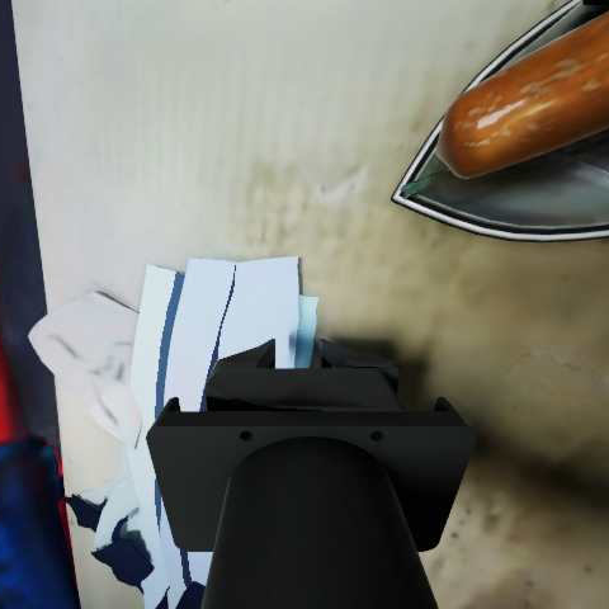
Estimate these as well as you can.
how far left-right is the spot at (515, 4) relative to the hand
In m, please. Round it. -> Right: 0.12 meters
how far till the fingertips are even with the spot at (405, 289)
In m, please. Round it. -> 0.02 meters
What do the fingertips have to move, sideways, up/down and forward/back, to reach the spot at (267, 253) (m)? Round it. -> Left: 0.02 meters, then up: 0.06 meters, then forward: 0.06 meters
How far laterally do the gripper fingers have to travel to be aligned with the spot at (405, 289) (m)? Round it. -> Right: 0.08 meters
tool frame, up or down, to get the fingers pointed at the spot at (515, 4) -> Up
